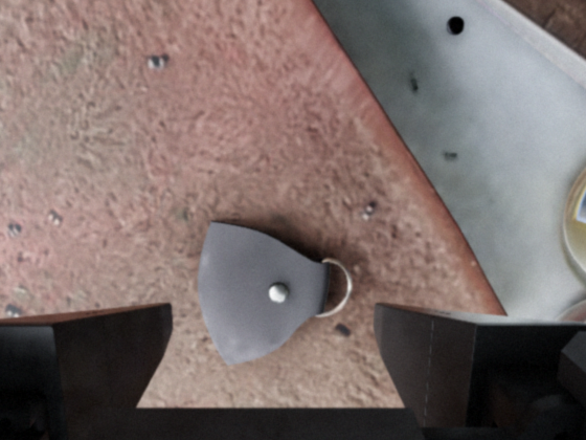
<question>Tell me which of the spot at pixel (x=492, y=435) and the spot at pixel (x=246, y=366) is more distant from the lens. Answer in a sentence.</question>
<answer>The spot at pixel (x=246, y=366) lies farther out.</answer>
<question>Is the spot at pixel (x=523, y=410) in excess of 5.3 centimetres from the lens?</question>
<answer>Yes.</answer>
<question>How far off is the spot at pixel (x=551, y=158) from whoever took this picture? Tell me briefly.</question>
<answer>About 25.1 centimetres from the camera.</answer>
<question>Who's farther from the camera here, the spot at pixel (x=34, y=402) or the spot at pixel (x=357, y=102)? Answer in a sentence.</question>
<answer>It would be the spot at pixel (x=357, y=102).</answer>
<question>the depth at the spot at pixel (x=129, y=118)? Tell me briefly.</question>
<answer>18.2 centimetres or so.</answer>
